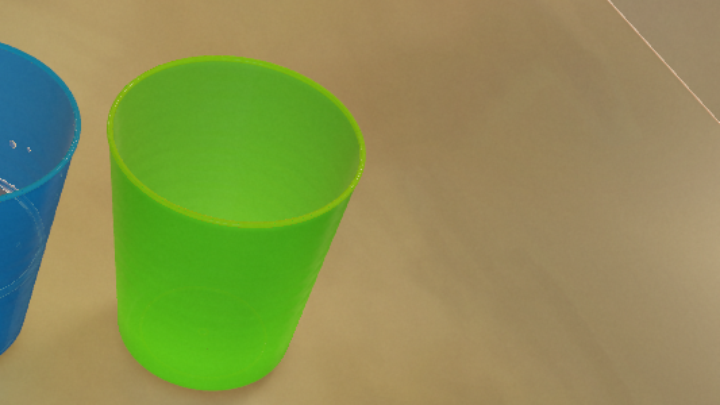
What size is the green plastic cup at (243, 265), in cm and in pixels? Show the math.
Actual size ≈ 9.9 cm
Edges: (231, 55), (250, 383)
Size in pixels = √((250 − 231)² + (383 − 55)²) = 329 px
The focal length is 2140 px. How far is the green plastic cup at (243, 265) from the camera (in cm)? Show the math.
Distance from the camera = focal length × actual size ÷ size in pixels = 2140 × 9.9 ÷ 329 = 64.4 cm
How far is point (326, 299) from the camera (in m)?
0.688
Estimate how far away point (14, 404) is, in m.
0.634
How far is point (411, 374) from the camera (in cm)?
66.8
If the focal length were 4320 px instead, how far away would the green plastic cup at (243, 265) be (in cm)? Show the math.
Distance from the camera = focal length × actual size ÷ size in pixels = 4320 × 9.9 ÷ 329 = 130.0 cm
